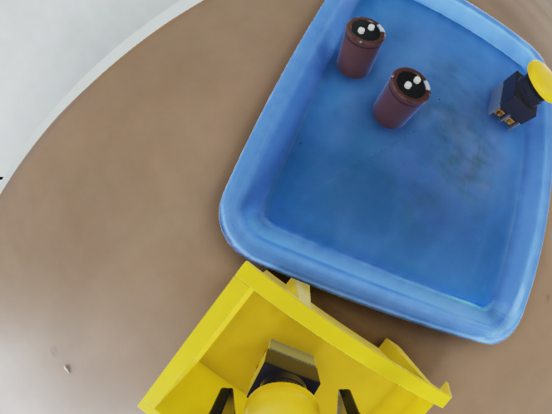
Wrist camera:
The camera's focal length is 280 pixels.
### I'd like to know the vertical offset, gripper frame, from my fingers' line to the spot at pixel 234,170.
up 13.6 centimeters

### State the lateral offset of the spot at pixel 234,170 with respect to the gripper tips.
left 3.4 centimeters

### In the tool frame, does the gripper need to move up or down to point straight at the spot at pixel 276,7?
up

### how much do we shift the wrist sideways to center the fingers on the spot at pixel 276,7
left 1.3 centimeters

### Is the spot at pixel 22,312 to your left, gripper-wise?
yes

